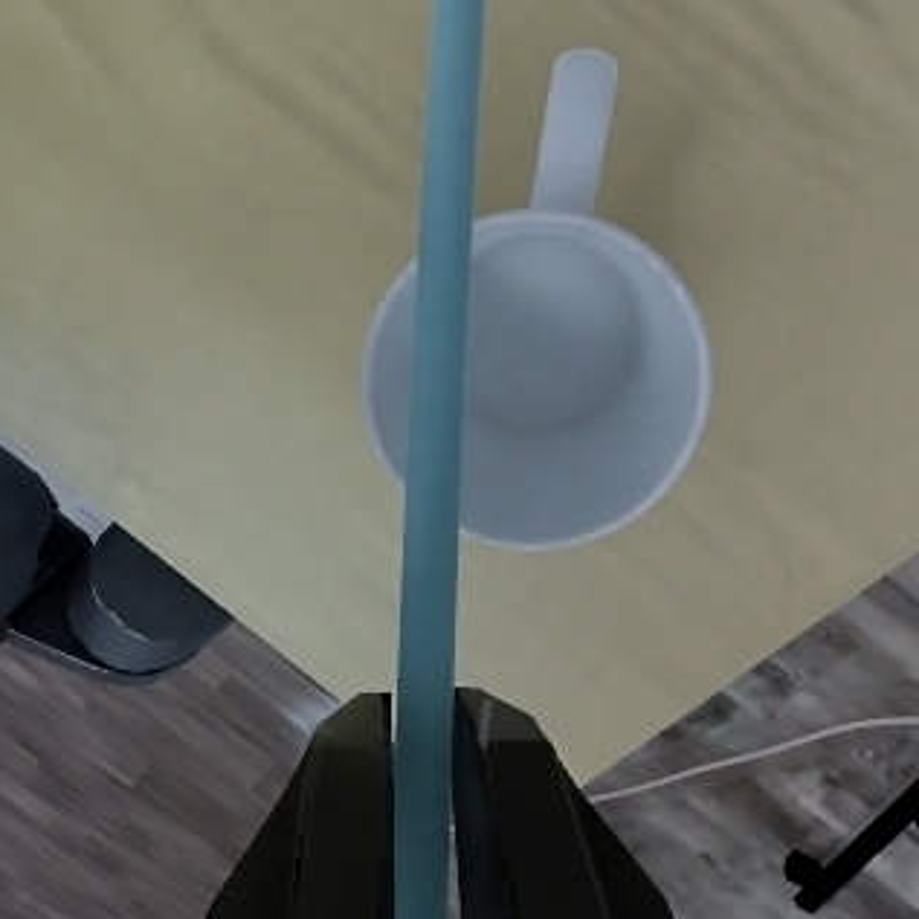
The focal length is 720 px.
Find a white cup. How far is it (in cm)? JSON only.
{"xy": [607, 349], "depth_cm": 27.4}
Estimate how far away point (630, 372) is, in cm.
27.2
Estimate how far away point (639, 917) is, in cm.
6.2
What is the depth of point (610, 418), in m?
0.269
